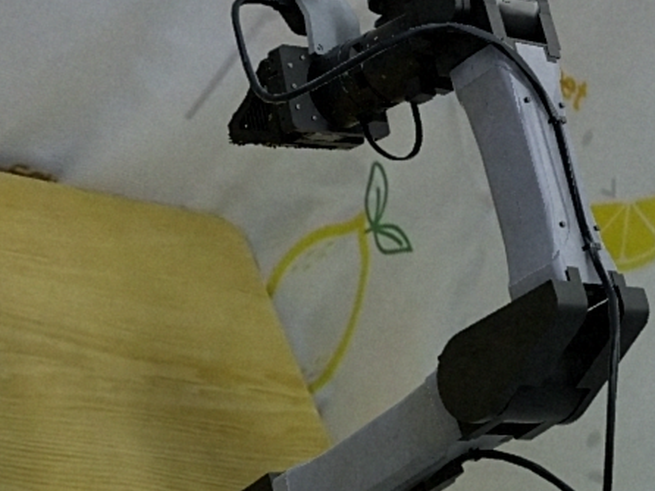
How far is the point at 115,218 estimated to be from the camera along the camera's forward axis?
7.260 feet

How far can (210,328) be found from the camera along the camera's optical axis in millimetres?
2173

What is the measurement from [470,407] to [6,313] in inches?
22.07

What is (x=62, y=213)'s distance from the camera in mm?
2173

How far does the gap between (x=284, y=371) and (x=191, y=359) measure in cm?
10.3

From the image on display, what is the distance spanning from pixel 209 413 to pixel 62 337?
14.4 cm

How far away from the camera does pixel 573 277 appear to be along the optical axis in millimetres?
1577

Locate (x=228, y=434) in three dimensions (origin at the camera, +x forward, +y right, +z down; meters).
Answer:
(2.079, -0.085, 0.162)

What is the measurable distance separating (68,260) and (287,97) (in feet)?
1.75

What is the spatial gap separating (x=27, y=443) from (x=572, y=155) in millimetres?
545

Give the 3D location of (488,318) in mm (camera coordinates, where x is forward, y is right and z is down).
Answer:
(1599, 106, 48)

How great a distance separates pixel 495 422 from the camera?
1.61 metres

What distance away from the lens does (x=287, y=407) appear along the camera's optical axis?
7.061 feet

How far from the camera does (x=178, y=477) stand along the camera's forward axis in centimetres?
200.2

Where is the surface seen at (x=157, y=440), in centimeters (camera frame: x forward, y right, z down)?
(202.1, -14.2, 16.2)

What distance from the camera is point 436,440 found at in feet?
5.42

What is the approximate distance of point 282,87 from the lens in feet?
5.77
